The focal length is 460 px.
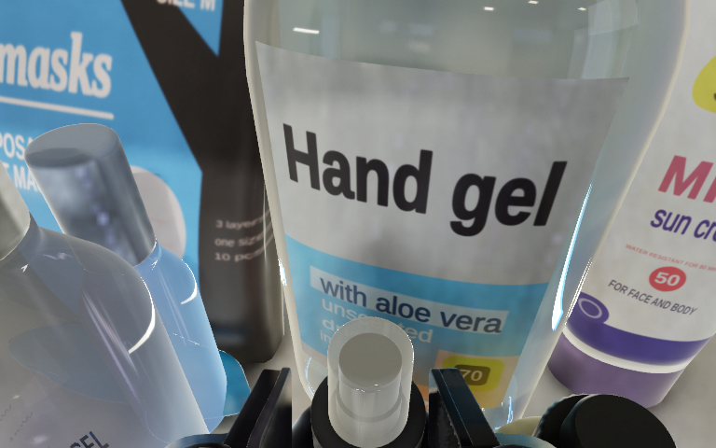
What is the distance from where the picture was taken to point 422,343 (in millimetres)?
139

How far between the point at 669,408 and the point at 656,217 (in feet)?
0.367

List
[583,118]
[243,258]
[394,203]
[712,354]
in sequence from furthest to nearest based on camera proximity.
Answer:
1. [712,354]
2. [243,258]
3. [394,203]
4. [583,118]

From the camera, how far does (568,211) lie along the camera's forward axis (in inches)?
3.98

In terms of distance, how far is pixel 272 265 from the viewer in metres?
0.214

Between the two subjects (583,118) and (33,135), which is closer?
(583,118)

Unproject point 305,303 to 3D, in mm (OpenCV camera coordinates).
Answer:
(-18, 27, 153)

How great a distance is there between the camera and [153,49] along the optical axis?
17.6cm

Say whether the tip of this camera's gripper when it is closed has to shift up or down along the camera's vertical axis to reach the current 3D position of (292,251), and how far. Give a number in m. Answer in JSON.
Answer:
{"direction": "up", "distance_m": 0.037}

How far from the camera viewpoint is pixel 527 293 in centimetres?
11.9

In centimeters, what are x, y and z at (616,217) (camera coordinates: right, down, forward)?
(9.1, -0.2, 16.3)

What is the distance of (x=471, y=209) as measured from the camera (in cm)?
10.3

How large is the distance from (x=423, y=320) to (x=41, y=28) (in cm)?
19.0

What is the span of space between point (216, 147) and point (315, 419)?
0.384 feet

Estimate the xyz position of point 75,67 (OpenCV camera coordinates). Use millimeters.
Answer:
(-115, -63, 187)

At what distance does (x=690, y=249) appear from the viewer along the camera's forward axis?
156 mm

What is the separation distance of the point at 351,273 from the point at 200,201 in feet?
0.291

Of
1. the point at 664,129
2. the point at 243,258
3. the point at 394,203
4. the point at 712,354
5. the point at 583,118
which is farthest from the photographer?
the point at 712,354

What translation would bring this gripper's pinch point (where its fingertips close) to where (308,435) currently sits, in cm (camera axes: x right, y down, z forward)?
(-1.4, 1.0, 0.6)

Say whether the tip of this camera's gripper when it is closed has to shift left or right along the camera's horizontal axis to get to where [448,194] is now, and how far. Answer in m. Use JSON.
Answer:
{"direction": "right", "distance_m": 0.019}

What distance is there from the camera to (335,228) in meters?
0.122

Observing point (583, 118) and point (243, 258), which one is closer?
point (583, 118)

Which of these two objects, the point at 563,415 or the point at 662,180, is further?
the point at 662,180

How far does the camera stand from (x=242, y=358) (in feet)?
0.743

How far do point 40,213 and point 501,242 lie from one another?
209 millimetres

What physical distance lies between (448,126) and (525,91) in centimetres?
1.5

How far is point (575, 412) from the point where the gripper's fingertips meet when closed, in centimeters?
4.9
